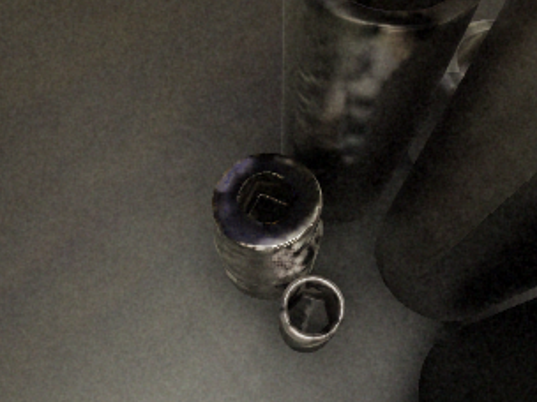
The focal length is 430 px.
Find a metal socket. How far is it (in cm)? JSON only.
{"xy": [403, 6], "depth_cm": 7.3}
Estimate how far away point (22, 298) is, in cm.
9.0
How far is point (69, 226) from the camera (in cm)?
9.8
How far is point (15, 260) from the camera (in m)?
0.094
